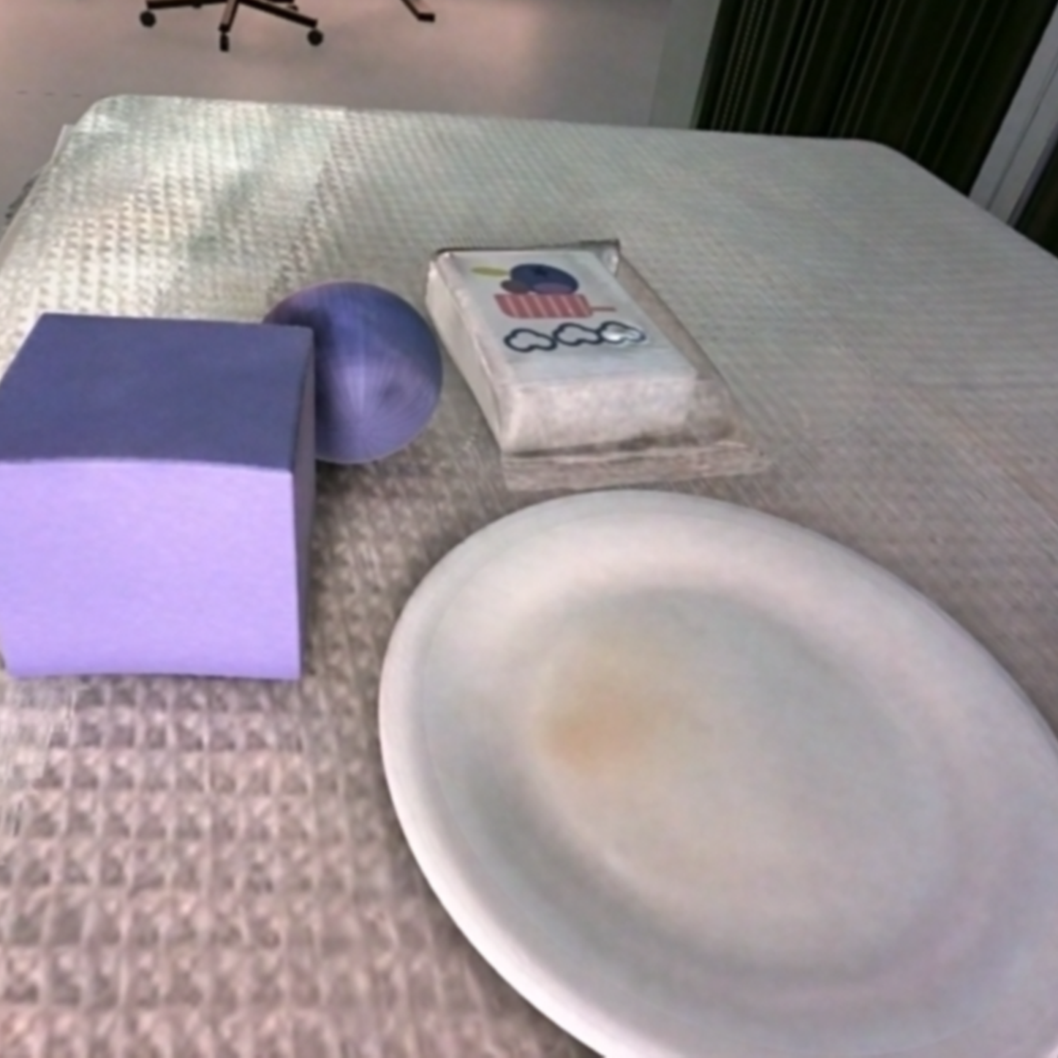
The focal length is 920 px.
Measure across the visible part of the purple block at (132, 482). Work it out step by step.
Real size ≈ 9.1 cm
Opposite edges: (131, 673), (133, 316)
Size in the image = √((133 - 131)² + (673 - 316)²) = 357 px
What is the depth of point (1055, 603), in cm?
30.1
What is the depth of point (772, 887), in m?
0.207
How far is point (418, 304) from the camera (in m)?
0.408
